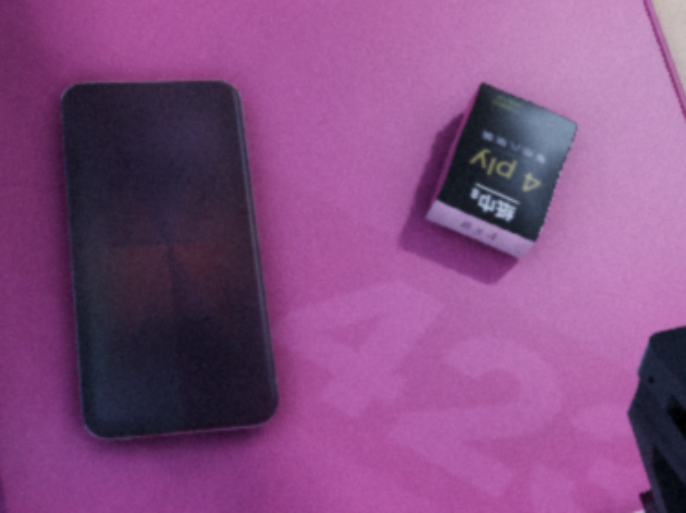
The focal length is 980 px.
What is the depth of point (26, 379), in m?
0.382
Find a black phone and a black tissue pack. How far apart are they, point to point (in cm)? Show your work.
Black phone: at (135, 146), depth ≈ 40.6 cm
Black tissue pack: at (503, 162), depth ≈ 42.0 cm
Gap in the image plane ≈ 15.6 cm
Depth gap = 42.0 - 40.6 = 1.4 cm
Straight-line distance = √(gap in the image plane² + depth gap²) = √(15.6² + 1.4²) = 15.7 cm
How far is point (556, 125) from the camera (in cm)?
42.9
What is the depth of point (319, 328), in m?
0.408
